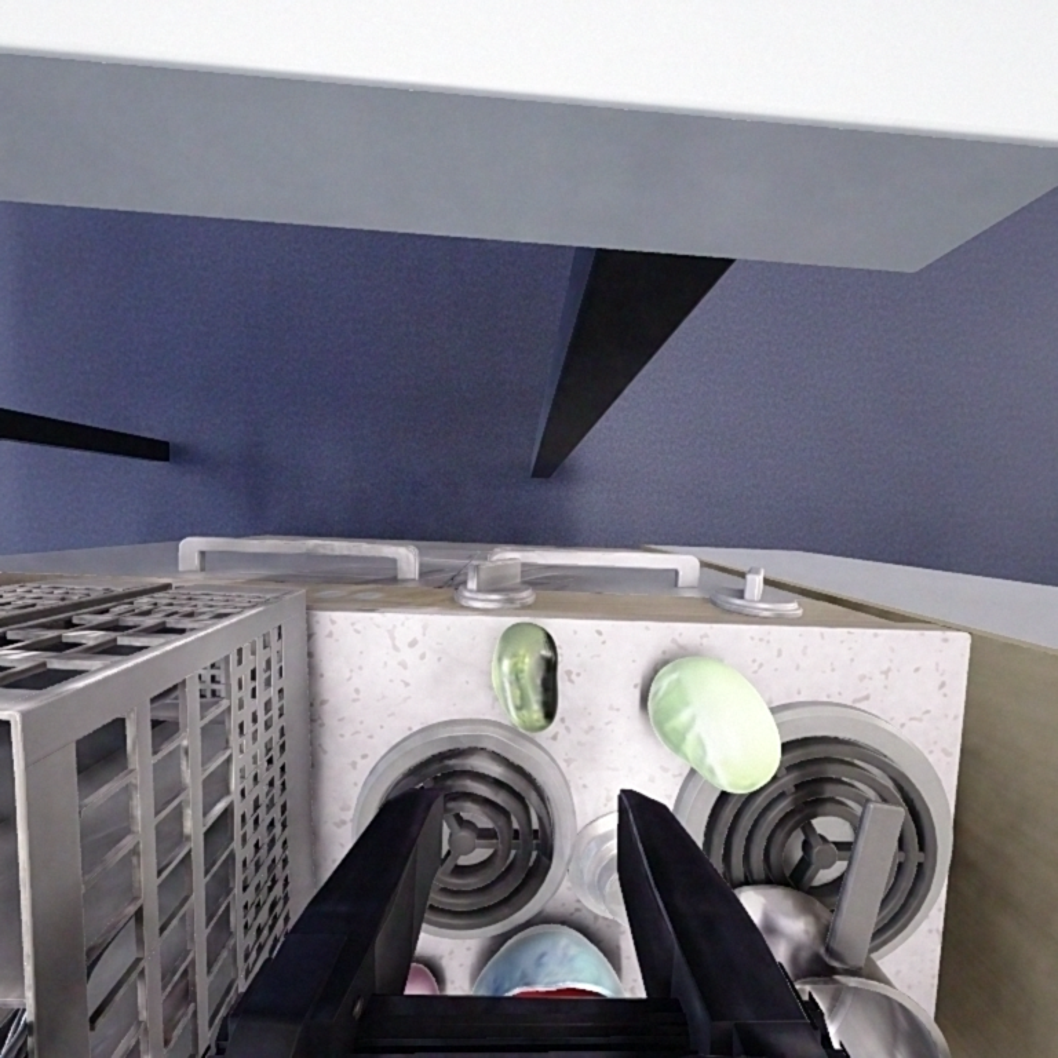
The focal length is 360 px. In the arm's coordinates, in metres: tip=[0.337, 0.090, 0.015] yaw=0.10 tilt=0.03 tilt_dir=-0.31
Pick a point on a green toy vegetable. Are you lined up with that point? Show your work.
Green toy vegetable: pixel (525, 656)
Going straight down, the gripper lands at: (524, 712)
Gap right in the image: about 0.001 m
Gap up in the image: about 0.022 m
Image right, in the arm's axes = (cos(yaw), sin(yaw)) = (cos(0.10), sin(0.10)) = (0.995, 0.100)
Image up, in the arm's axes = (-sin(yaw), cos(yaw)) = (-0.100, 0.995)
Move = gap right * image right + gap up * image up = 0.001 * (0.995, 0.100) + 0.022 * (-0.100, 0.995) = (-0.001, 0.022) m
New position = tip + move = (0.337, 0.090) + (-0.001, 0.022) = (0.336, 0.112) m
Distance to move = sqrt((-0.001)^2 + 0.022^2) = 0.022 m
Lined up (within 0.02 m)? 0.022 >= 0.02, so no
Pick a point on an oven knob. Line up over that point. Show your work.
Oven knob: pixel (781, 604)
Going straight down, the gripper lands at: (524, 712)
Gap right in the image: about 0.175 m
Gap up in the image: about 0.026 m
Image right, in the arm's axes = (cos(yaw), sin(yaw)) = (cos(0.10), sin(0.10)) = (0.995, 0.100)
Image up, in the arm's axes = (-sin(yaw), cos(yaw)) = (-0.100, 0.995)
Move = gap right * image right + gap up * image up = 0.175 * (0.995, 0.100) + 0.026 * (-0.100, 0.995) = (0.172, 0.043) m
New position = tip + move = (0.337, 0.090) + (0.172, 0.043) = (0.509, 0.133) m
Distance to move = sqrt(0.172^2 + 0.043^2) = 0.177 m
Lined up to begin with (within 0.02 m)? 0.177 >= 0.02, so no
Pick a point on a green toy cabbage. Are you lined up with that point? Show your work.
Green toy cabbage: pixel (734, 754)
Going straight down, the gripper lands at: (524, 712)
Gap right in the image: about 0.085 m
Gap up in the image: about -0.010 m
Image right, in the arm's axes = (cos(yaw), sin(yaw)) = (cos(0.10), sin(0.10)) = (0.995, 0.100)
Image up, in the arm's axes = (-sin(yaw), cos(yaw)) = (-0.100, 0.995)
Move = gap right * image right + gap up * image up = 0.085 * (0.995, 0.100) + (-0.010) * (-0.100, 0.995) = (0.086, -0.001) m
New position = tip + move = (0.337, 0.090) + (0.086, -0.001) = (0.423, 0.089) m
Distance to move = sqrt(0.086^2 + (-0.001)^2) = 0.086 m
Lined up (within 0.02 m)? 0.086 >= 0.02, so no
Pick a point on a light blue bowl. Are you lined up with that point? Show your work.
Light blue bowl: pixel (548, 963)
Going straight down, the gripper lands at: (524, 712)
Gap right in the image: about 0.012 m
Gap up in the image: about -0.132 m
Image right, in the arm's axes = (cos(yaw), sin(yaw)) = (cos(0.10), sin(0.10)) = (0.995, 0.100)
Image up, in the arm's axes = (-sin(yaw), cos(yaw)) = (-0.100, 0.995)
Move = gap right * image right + gap up * image up = 0.012 * (0.995, 0.100) + (-0.132) * (-0.100, 0.995) = (0.025, -0.130) m
New position = tip + move = (0.337, 0.090) + (0.025, -0.130) = (0.362, -0.040) m
Distance to move = sqrt(0.025^2 + (-0.130)^2) = 0.132 m
Lined up (within 0.02 m)? 0.132 >= 0.02, so no
